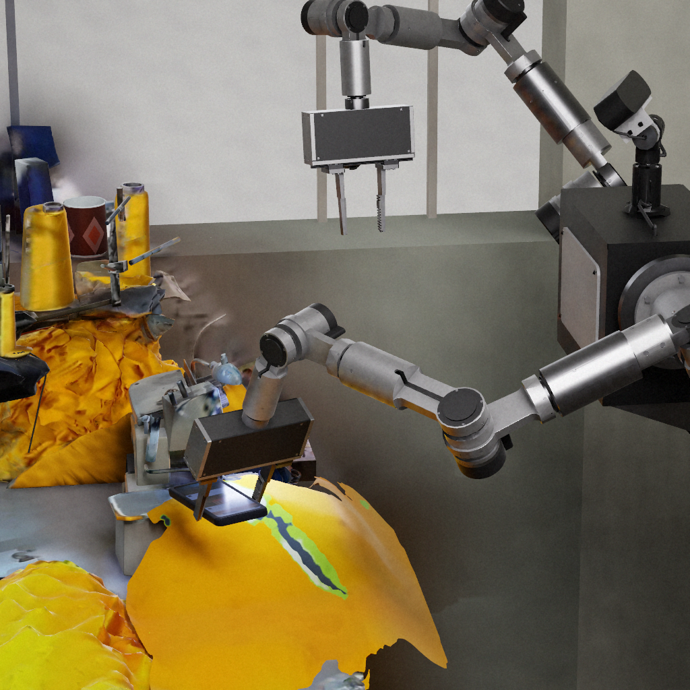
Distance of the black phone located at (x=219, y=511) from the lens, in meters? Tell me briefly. In this image, the depth of the black phone located at (x=219, y=511) is roughly 3.40 m.
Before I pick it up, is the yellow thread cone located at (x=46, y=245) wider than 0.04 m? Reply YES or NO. YES.
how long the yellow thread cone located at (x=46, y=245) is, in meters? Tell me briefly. The actual length of the yellow thread cone located at (x=46, y=245) is close to 0.17 m.
